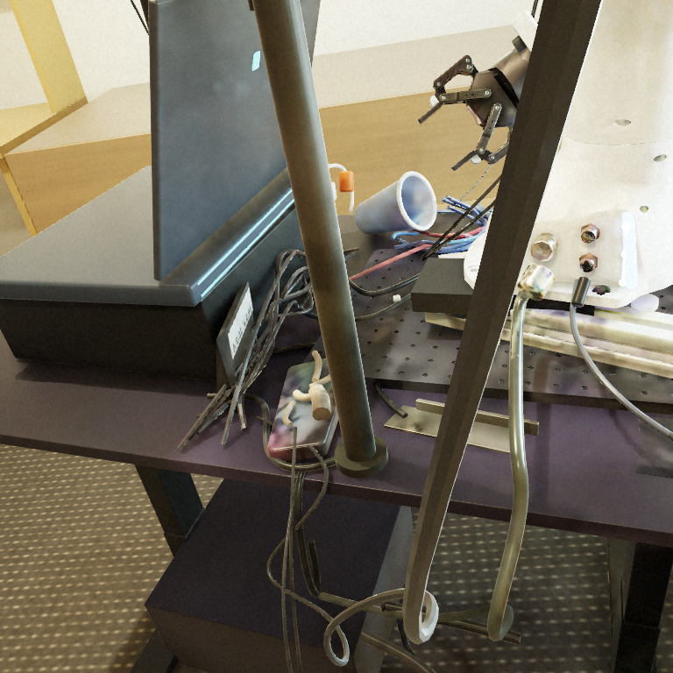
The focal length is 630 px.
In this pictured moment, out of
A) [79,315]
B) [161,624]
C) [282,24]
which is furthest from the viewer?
[161,624]

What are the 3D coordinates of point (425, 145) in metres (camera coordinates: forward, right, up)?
(1.454, 0.207, 0.445)

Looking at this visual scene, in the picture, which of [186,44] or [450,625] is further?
[450,625]

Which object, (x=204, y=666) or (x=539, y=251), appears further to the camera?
(x=204, y=666)

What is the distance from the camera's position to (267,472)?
57.6 centimetres

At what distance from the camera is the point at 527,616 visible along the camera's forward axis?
113.9 centimetres

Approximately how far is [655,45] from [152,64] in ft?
1.31

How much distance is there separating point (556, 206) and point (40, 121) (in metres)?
1.78

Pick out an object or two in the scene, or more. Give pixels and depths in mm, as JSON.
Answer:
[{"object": "grey cable", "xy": [609, 388], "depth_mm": 507}]

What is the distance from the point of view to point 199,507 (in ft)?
3.96

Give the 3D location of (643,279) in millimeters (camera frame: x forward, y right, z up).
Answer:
(589, 289, 54)

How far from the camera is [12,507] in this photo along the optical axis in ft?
5.33

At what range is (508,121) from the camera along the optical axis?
86.0 centimetres

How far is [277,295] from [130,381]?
202 mm

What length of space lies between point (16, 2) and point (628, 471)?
2.05m

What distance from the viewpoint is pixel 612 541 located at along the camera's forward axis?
47.16 inches

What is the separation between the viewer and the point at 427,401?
23.82 inches

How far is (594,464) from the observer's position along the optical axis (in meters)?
0.53
